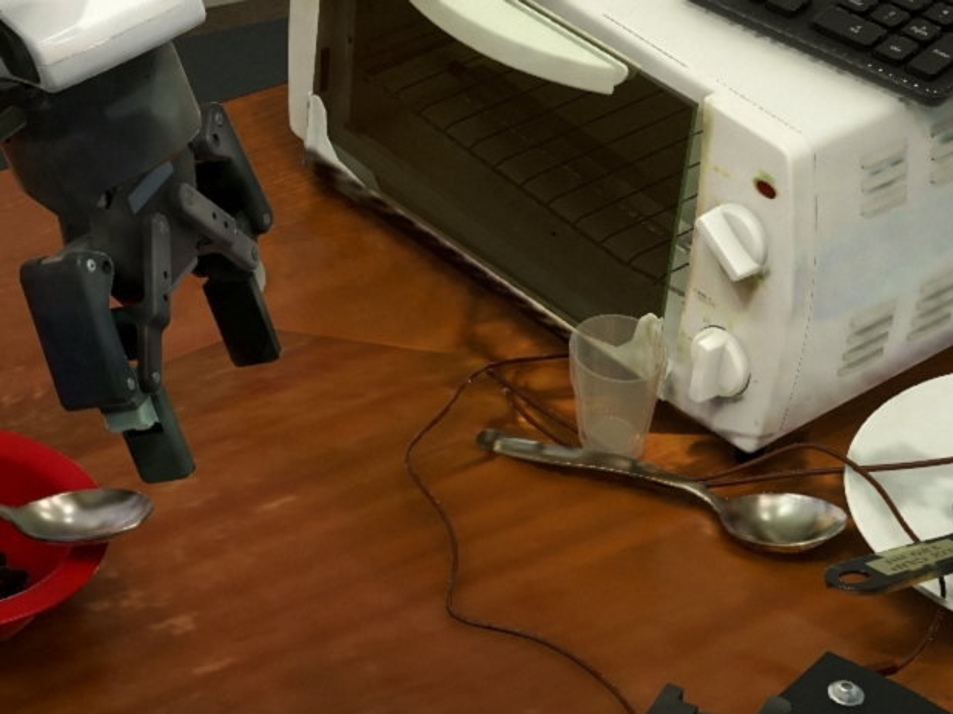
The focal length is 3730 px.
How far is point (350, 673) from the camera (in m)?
1.760
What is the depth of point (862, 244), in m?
1.843
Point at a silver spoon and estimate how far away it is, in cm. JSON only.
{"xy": [102, 526], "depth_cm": 174.3}
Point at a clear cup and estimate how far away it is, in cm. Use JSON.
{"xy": [608, 394], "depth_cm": 186.0}
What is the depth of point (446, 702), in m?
1.750
